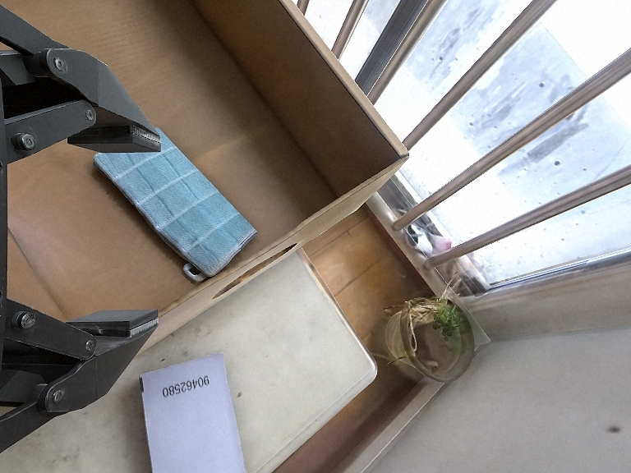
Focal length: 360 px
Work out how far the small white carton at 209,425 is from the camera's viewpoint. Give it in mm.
approx. 244 millimeters
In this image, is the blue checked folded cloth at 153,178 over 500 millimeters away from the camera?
no
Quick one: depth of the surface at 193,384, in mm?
approx. 248 millimeters
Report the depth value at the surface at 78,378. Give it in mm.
approx. 102 millimeters
